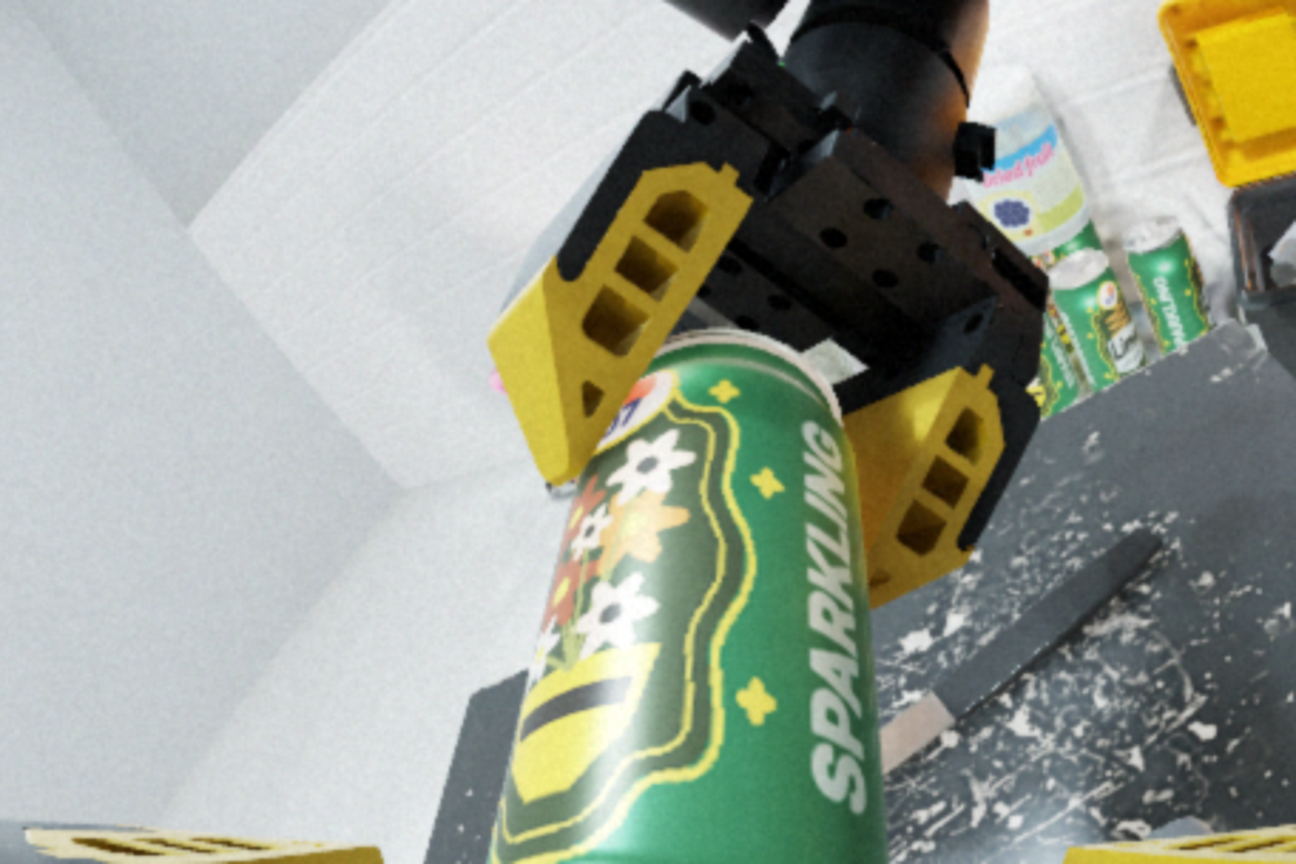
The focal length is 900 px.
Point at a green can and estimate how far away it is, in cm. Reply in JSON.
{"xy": [626, 822], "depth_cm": 9.6}
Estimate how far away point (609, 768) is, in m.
0.10
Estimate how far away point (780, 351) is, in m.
0.18
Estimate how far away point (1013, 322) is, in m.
0.19
